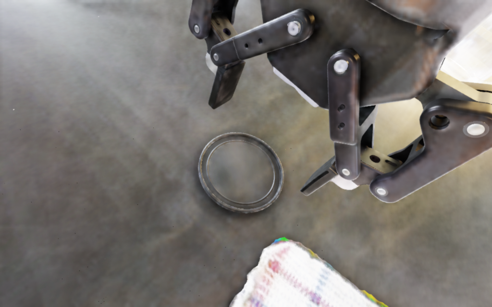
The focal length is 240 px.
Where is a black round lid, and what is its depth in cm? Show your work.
Position in the image: (240, 179)
Endpoints: (198, 172), (283, 172)
Apparent size = 283 - 198 = 85 px
True size ~ 8.2 cm
Distance from the camera = focal length * true size / apparent size = 240 * 8.2 / 85 = 23.2 cm
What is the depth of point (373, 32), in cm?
8.7
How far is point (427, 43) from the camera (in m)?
0.079
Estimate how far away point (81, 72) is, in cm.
22.9
